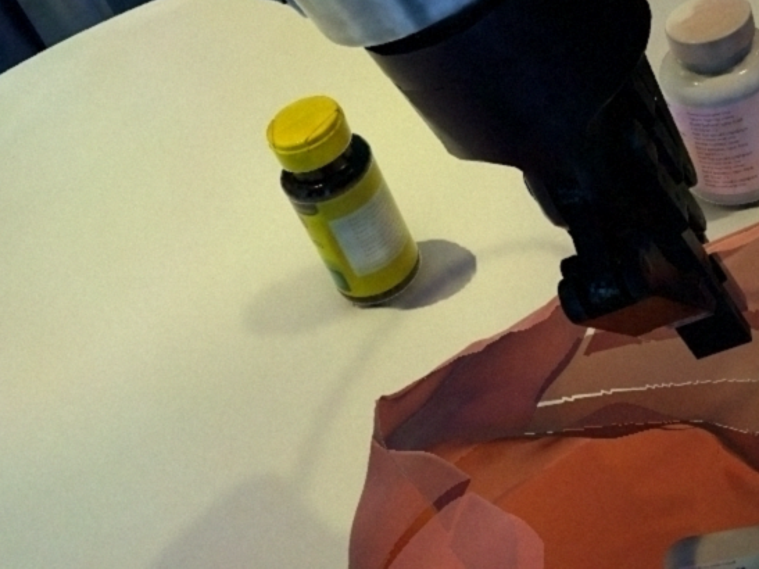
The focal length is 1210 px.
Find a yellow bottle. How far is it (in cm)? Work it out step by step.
Position in the image: (346, 206)
Edge pixels: (313, 245), (396, 203)
Size in pixels = √((396 - 313)² + (245 - 203)²) = 93 px
Actual size ≈ 4.8 cm
Depth = focal length · actual size / size in pixels = 1210 · 4.8 / 93 = 62.5 cm
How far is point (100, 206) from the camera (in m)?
0.82
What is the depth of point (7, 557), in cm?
61.3
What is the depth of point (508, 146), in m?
0.34
